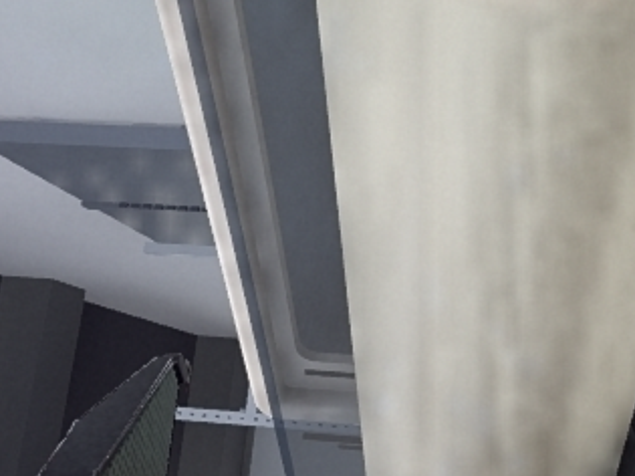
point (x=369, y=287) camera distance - 8 centimetres
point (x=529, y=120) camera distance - 6 centimetres
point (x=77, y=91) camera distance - 132 centimetres
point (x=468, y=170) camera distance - 6 centimetres
